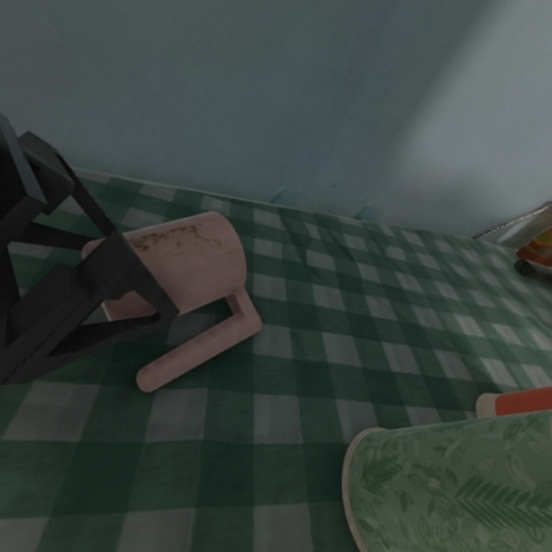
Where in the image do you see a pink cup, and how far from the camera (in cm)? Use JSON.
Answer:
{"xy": [204, 269], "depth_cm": 17.9}

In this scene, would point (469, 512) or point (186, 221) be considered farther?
point (186, 221)

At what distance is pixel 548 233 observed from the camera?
0.506m

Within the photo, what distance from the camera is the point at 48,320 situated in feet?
0.285

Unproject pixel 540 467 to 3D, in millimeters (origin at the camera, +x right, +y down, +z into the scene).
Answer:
(99, 71, 97)

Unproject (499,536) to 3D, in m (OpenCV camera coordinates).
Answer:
(0.088, 0.102, 0.103)

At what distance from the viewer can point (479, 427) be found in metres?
0.127

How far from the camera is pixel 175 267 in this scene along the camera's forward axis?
0.166 m

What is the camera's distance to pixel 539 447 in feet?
0.329

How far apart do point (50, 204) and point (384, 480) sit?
237mm

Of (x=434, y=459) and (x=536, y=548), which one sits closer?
(x=536, y=548)

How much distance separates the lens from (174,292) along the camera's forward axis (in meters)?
0.168

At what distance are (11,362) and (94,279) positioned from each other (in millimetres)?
37

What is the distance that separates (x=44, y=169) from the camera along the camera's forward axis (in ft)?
0.359

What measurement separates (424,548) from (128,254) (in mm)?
196

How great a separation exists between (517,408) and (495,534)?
18.3 centimetres

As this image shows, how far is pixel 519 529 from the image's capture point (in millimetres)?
98

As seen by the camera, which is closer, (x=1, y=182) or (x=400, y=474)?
(x=1, y=182)
